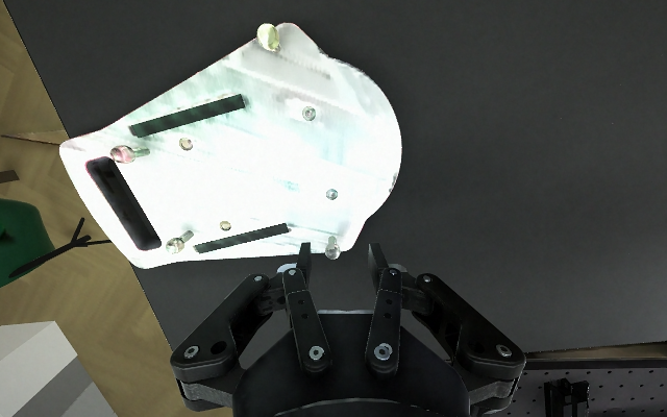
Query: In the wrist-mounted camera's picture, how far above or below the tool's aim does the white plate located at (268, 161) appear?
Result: up: 0.070 m
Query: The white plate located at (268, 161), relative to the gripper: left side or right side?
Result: left
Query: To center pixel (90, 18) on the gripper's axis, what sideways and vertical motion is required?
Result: left: 0.190 m; up: 0.175 m
